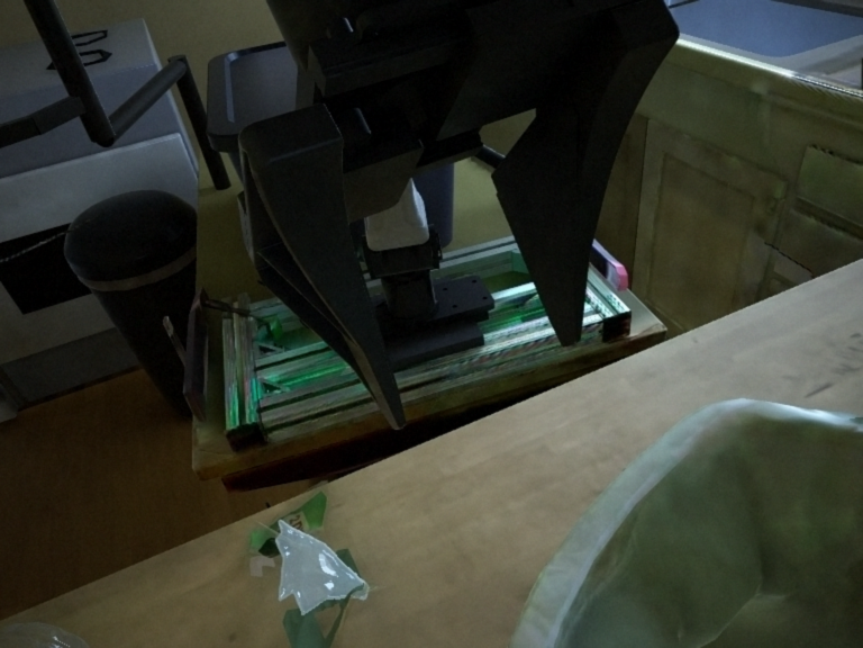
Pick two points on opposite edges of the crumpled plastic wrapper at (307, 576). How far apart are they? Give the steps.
Real span ≈ 7.2 cm
Edge pixels: (265, 600), (356, 549)
Apparent span = √((356 - 265)² + (600 - 549)²) = 104 px
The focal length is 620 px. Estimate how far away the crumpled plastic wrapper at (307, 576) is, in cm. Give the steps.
Distance = focal length × real span / apparent span = 620 × 7.2 / 104 = 42.9 cm
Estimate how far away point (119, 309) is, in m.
1.589
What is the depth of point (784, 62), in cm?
116.8
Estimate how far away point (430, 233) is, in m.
0.684
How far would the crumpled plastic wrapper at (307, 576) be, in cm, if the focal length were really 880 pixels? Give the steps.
Distance = focal length × real span / apparent span = 880 × 7.2 / 104 = 60.9 cm
